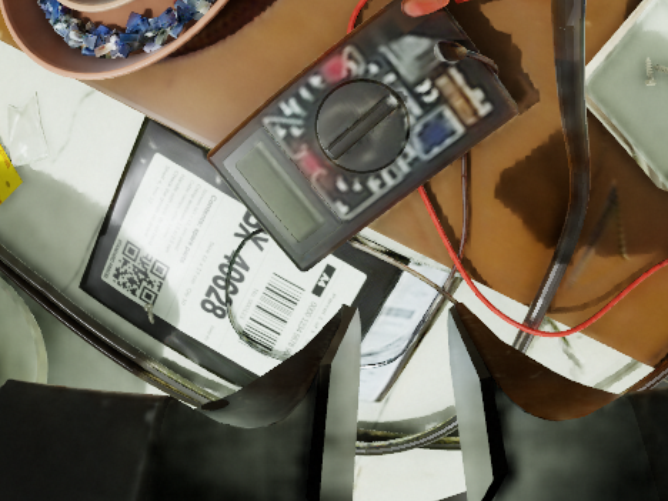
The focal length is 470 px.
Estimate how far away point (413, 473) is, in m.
0.321
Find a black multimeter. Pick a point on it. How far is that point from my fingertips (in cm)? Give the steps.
Where the fingertips would meet: at (400, 302), depth: about 14.0 cm
Black multimeter: at (340, 104), depth: about 19.1 cm
Ahead = object depth - fingertip depth = 19.1 - 14.0 = 5.1 cm
Right of the fingertips: about -2.5 cm
Down from the fingertips: about -7.4 cm
Straight-line distance = sqrt(ahead^2 + right^2 + down^2) = sqrt(5.1^2 + (-2.5)^2 + (-7.4)^2) = 9.3 cm
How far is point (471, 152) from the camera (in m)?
0.225
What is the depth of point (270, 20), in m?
0.204
